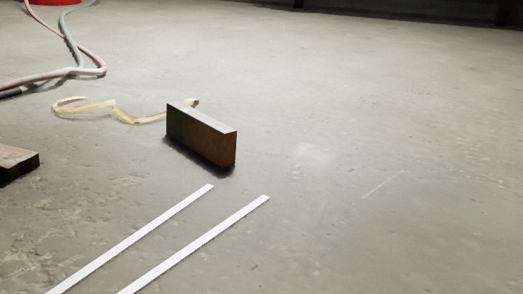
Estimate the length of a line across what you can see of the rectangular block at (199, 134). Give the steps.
True size ≈ 7.3 cm
Endpoints: (192, 149), (209, 116)
Apparent size = √((209 − 192)² + (149 − 116)²) = 37 px
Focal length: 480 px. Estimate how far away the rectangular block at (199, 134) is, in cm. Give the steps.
Depth = focal length × true size / apparent size = 480 × 7.3 / 37 = 94.7 cm
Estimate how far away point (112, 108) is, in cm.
108.9
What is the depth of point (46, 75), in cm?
122.8
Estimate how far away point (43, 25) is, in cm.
204.1
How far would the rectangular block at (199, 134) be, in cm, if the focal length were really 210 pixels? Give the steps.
Depth = focal length × true size / apparent size = 210 × 7.3 / 37 = 41.4 cm
